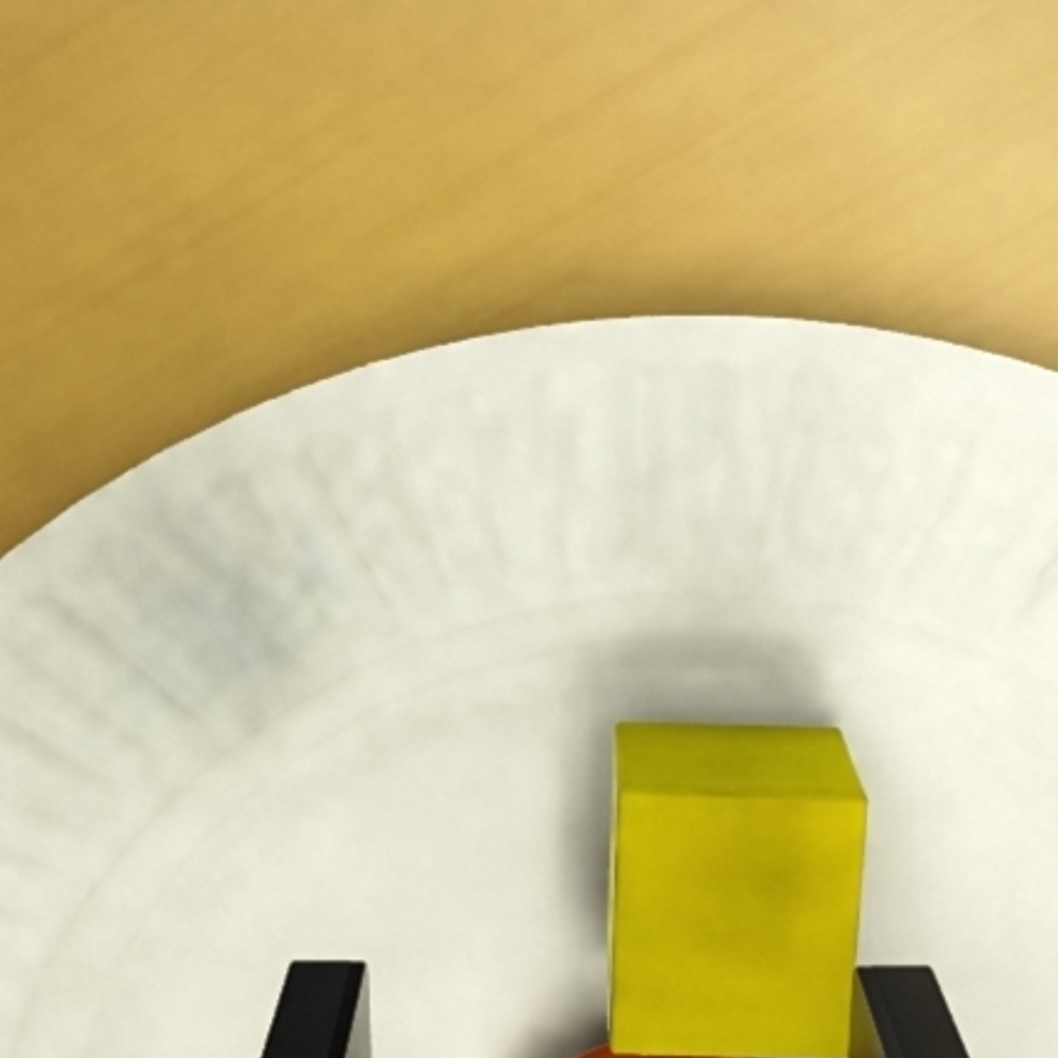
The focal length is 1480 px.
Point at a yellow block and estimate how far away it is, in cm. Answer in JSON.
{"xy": [772, 833], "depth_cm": 15.4}
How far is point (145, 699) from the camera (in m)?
0.157
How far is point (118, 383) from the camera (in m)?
0.165
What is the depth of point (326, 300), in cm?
16.2
